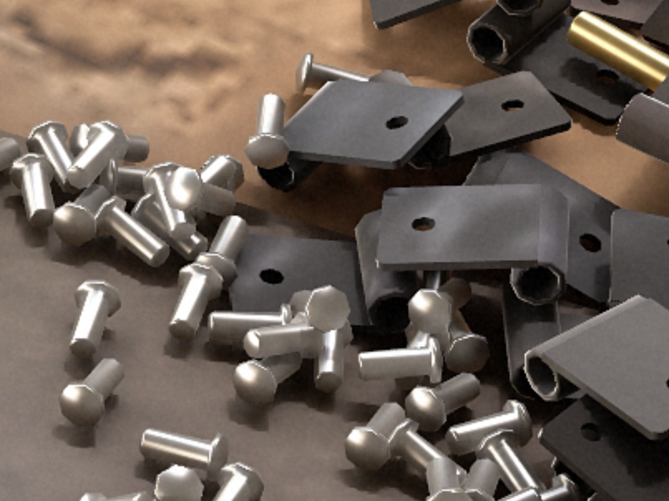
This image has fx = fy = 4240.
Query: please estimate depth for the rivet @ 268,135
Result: Roughly 596 mm.
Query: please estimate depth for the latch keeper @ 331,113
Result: Roughly 605 mm.
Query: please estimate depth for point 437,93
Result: Roughly 603 mm.
